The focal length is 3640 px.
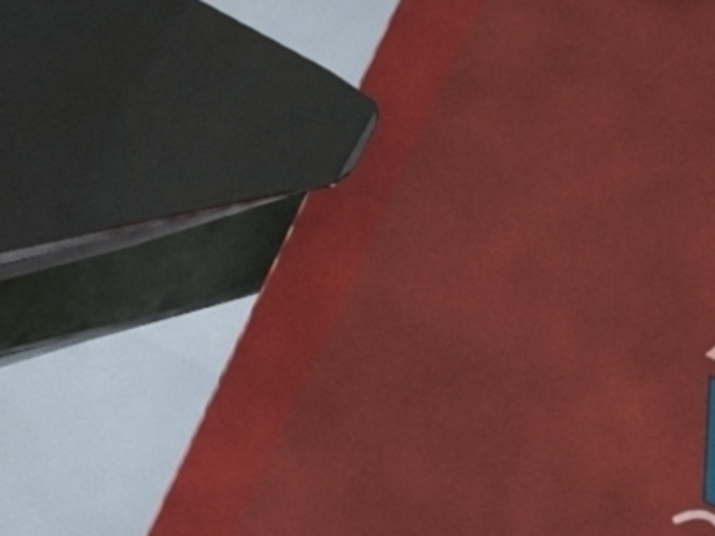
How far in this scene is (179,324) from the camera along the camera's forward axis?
2.571 ft

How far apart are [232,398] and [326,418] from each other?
1.4cm

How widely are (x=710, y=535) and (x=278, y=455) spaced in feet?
0.212

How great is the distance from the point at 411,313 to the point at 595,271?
0.028 metres

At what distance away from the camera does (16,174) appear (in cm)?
45.6

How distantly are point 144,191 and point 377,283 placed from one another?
0.079 m

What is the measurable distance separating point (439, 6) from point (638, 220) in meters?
0.043

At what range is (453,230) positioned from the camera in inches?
21.04

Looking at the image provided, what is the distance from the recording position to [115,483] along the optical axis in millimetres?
779

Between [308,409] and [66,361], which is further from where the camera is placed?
[66,361]

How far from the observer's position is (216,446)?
52.9 centimetres

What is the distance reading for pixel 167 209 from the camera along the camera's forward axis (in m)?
0.461

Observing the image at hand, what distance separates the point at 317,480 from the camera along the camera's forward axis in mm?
530

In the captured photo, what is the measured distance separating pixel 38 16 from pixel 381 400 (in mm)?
101

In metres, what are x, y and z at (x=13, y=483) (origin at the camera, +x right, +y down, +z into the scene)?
(-0.074, 0.046, 0.779)

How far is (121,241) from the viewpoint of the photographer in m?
0.467

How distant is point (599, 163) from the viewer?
537 millimetres

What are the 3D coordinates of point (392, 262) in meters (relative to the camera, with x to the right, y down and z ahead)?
(0.005, -0.001, 0.533)

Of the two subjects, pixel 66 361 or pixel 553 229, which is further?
pixel 66 361

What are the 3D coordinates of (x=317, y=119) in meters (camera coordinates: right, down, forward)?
(-0.005, -0.019, 0.465)
